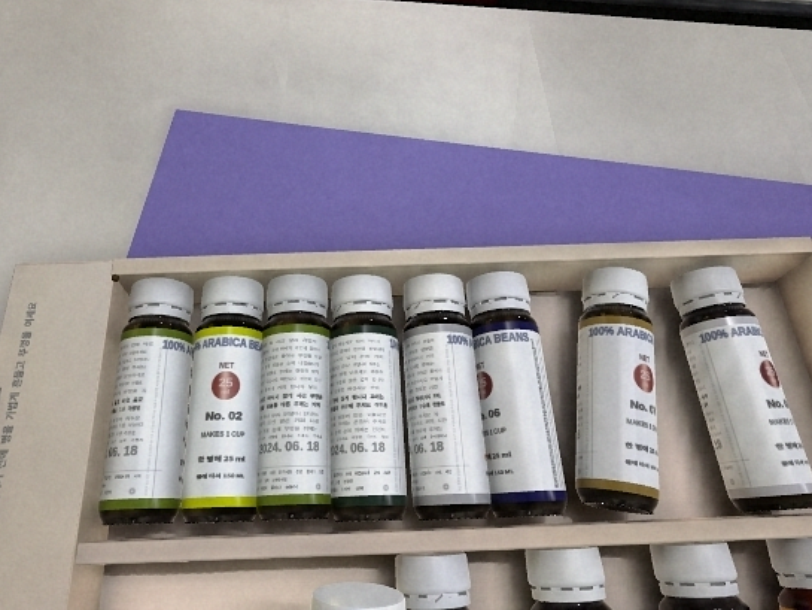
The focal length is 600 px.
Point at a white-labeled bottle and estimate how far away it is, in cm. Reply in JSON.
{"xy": [151, 413], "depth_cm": 18.8}
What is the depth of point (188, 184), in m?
0.251
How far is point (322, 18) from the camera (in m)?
0.291
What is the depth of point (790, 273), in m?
0.221
